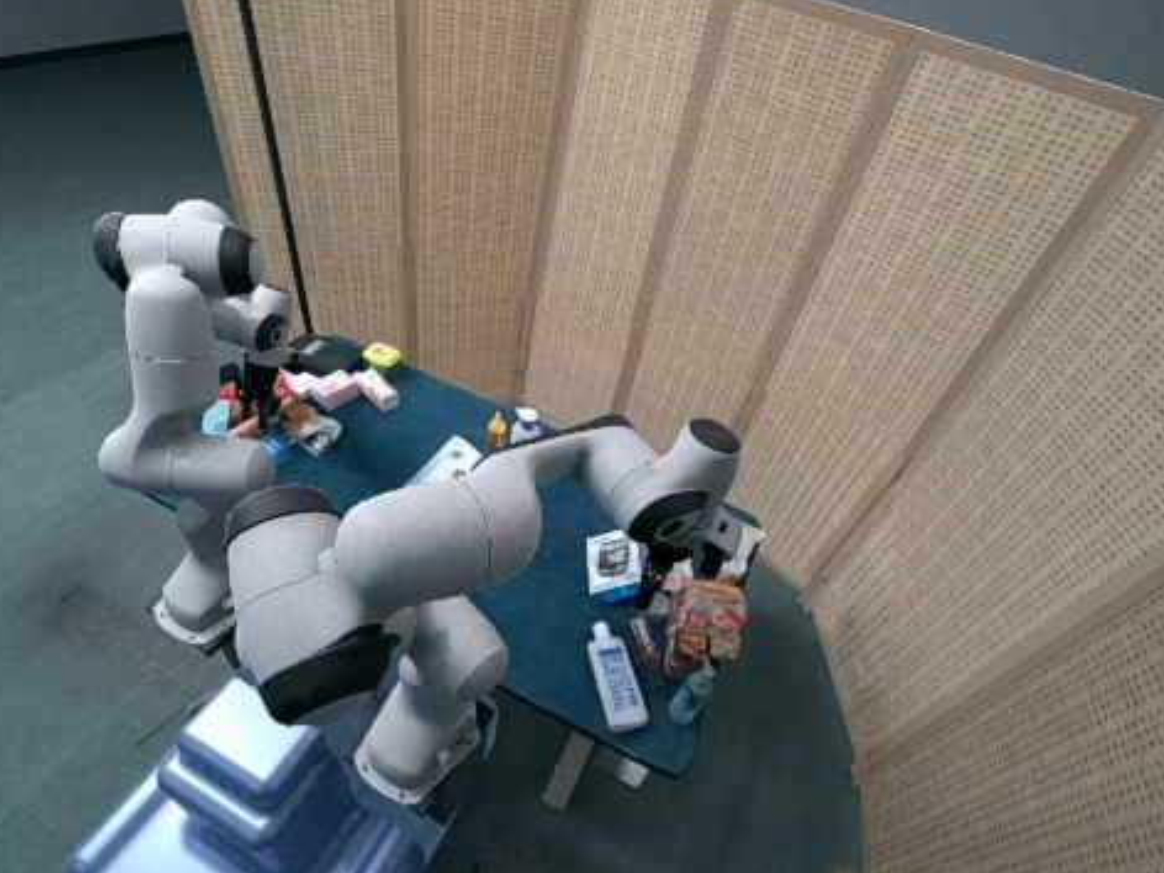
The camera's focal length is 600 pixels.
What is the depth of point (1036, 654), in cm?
130.5
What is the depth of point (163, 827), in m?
1.222
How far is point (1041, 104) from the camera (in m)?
1.259
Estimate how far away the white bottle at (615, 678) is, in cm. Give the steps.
Physical size ≈ 21.7 cm
Endpoints: (600, 622), (630, 729)
Apparent size = √((630 - 600)² + (729 - 622)²) = 111 px
Distance from the camera = focal length × physical size / apparent size = 600 × 21.7 / 111 = 117.3 cm
